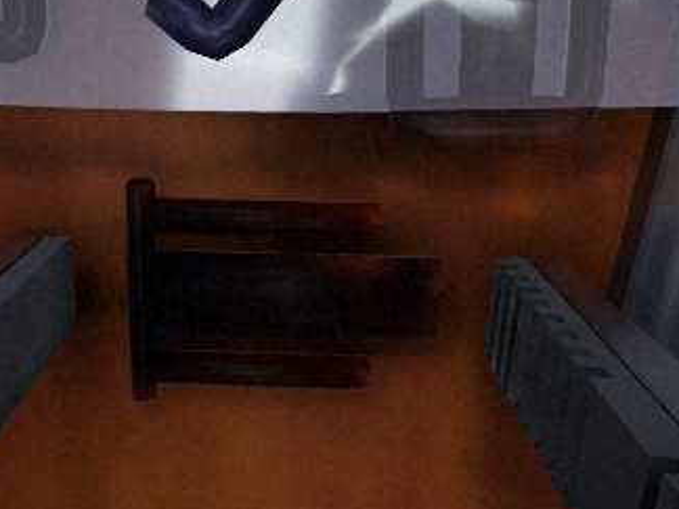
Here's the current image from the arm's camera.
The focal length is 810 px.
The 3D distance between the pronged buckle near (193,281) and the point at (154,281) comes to 0.5 cm.
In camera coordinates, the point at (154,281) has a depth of 9.8 cm.
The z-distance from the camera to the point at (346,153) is 10.0 cm.
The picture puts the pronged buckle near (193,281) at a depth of 9.8 cm.
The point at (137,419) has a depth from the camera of 10.7 cm.
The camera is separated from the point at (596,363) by 6.8 cm.
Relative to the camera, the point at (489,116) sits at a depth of 9.0 cm.
